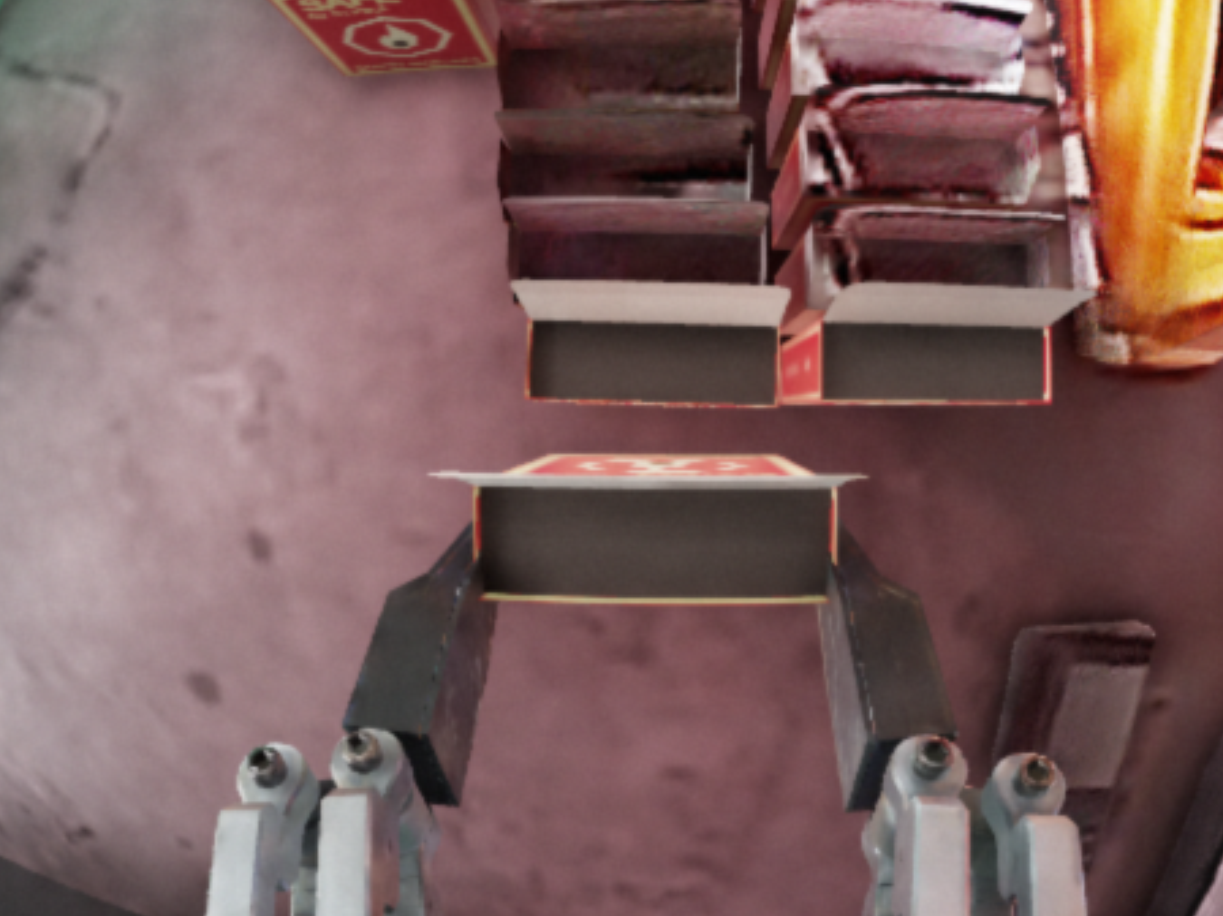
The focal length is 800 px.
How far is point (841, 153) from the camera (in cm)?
19.8
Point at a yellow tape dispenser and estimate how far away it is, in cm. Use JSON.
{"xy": [1164, 25], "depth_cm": 18.0}
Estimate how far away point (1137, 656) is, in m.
0.24
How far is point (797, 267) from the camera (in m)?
0.21
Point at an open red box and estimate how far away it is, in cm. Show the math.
Location: (746, 544)
Opposite edges: (473, 527), (836, 533)
Size in pixels = √((836 - 473)² + (533 - 527)²) = 363 px
Physical size ≈ 6.0 cm
Depth = focal length · physical size / size in pixels = 800 · 6.0 / 363 = 13.2 cm
